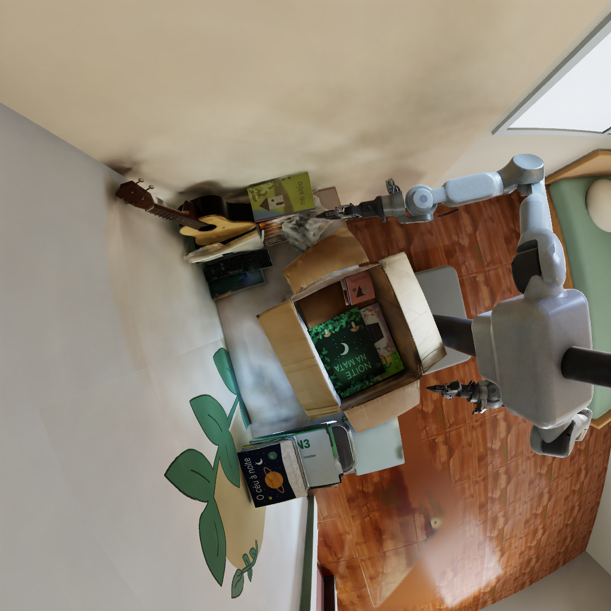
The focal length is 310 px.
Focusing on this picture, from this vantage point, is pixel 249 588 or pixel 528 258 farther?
pixel 249 588

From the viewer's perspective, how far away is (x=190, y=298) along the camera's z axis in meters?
0.944

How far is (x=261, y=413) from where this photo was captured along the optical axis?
1188 mm

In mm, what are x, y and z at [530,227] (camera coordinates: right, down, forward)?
(529, -184, 573)

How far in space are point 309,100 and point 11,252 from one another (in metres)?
0.630

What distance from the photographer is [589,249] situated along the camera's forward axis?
1.332 metres

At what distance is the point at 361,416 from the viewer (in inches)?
39.83

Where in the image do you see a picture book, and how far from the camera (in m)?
(373, 314), 1.133 m

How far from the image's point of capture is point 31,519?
205mm

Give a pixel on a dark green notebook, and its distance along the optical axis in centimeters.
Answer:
(255, 277), 114.8 centimeters

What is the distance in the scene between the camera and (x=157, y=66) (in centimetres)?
34.8

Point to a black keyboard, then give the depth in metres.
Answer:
[240, 262], 1.097 metres

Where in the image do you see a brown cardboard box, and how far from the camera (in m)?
(421, 328), 0.995 m

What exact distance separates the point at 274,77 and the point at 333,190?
0.716 m

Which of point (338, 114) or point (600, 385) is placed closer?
point (600, 385)

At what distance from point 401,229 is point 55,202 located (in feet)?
5.968

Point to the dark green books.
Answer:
(349, 334)

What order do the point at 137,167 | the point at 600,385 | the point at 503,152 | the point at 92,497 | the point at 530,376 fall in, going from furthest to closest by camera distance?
the point at 503,152 > the point at 137,167 > the point at 530,376 > the point at 600,385 > the point at 92,497

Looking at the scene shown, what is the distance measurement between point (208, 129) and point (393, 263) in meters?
0.703

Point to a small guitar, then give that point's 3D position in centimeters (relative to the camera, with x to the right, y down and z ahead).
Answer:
(206, 223), at (-29.3, -24.4, 86.2)

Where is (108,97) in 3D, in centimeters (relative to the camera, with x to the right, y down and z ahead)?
(-33.8, -35.7, 36.7)

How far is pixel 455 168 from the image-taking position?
1184 millimetres

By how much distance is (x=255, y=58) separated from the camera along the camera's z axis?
402 mm
